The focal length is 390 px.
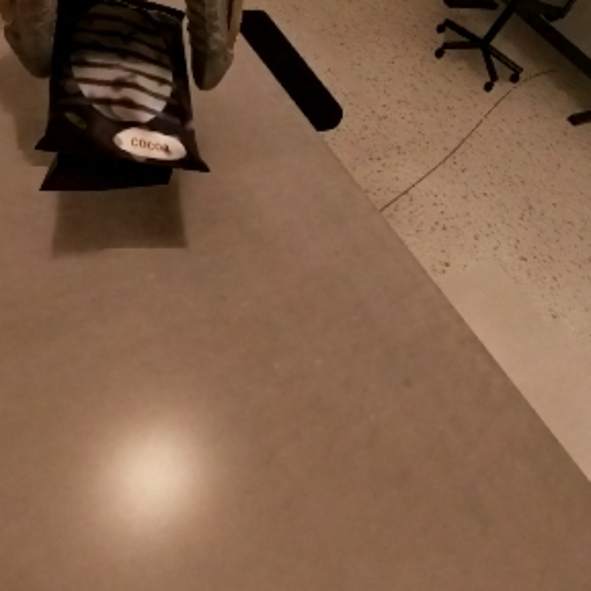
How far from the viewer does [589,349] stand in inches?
63.24

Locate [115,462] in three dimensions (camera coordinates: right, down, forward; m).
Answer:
(-0.067, 0.061, 0.146)

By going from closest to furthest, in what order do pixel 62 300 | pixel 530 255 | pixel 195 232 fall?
pixel 62 300, pixel 195 232, pixel 530 255

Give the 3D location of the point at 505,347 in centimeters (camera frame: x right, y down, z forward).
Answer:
(73.8, 17.5, 145.5)

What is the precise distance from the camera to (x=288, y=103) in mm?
281

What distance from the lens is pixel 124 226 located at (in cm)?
19.0

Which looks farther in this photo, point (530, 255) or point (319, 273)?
point (530, 255)

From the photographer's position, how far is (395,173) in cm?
170.9

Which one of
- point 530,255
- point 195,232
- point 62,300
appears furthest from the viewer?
point 530,255

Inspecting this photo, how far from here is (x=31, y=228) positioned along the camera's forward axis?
6.80 inches

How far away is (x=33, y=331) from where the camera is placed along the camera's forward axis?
15.5 cm

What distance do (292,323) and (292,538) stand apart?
8.9 cm

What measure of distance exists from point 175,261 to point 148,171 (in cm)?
5.0

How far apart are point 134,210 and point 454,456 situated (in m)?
0.199

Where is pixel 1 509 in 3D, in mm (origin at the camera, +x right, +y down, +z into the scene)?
(-97, 70, 129)

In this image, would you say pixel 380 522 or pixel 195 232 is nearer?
pixel 380 522

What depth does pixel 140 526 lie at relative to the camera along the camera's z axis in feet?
0.463

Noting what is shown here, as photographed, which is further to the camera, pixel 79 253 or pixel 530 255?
pixel 530 255

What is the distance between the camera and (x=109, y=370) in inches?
6.26

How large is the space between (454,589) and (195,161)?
20.3 centimetres

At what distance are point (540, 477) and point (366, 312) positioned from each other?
116 mm

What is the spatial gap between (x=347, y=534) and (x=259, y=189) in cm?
17.8

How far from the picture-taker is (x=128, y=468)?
147mm
